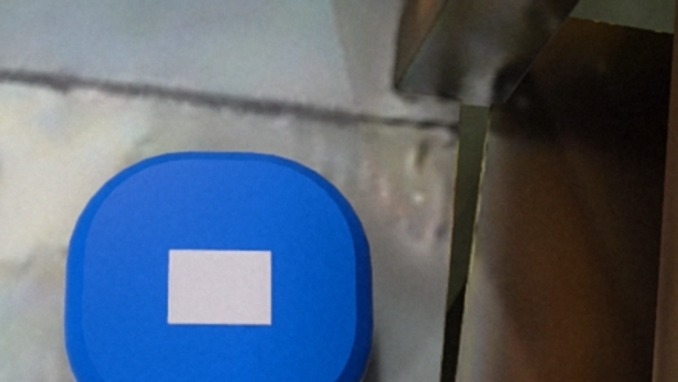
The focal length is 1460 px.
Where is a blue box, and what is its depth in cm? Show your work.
Position in the image: (245, 275)
Opposite edges: (64, 306), (373, 306)
Span in the image = 373 - 64 = 309 px
True span ≈ 7.3 cm
Distance from the camera = focal length × true span / span in the image = 1460 × 7.3 / 309 = 34.5 cm
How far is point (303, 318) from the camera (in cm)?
34.0
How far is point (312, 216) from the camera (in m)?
0.347
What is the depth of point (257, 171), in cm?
34.9
